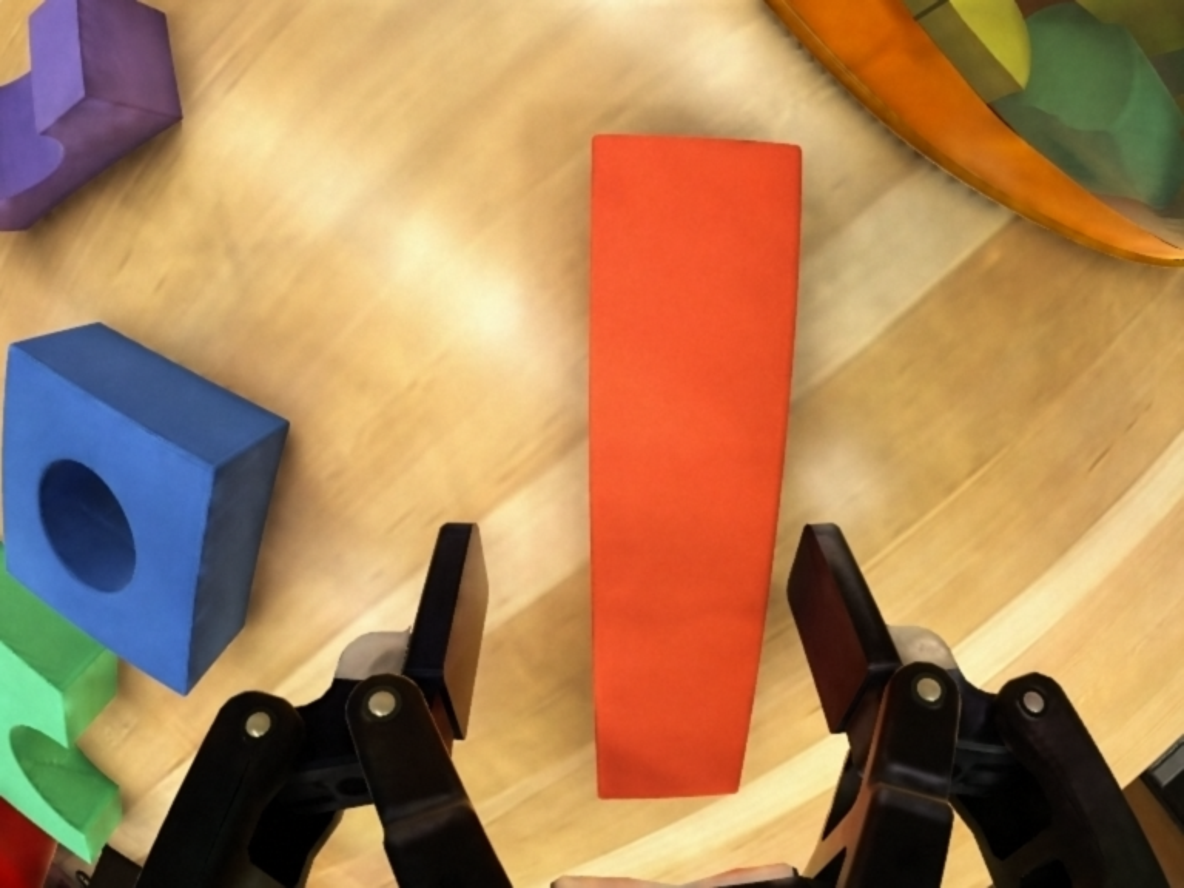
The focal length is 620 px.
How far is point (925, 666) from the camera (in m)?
0.081
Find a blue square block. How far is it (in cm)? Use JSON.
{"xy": [182, 529], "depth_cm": 11.7}
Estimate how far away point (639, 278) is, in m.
0.101
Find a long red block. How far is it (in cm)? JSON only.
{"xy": [655, 236], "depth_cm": 9.9}
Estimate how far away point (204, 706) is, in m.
0.182
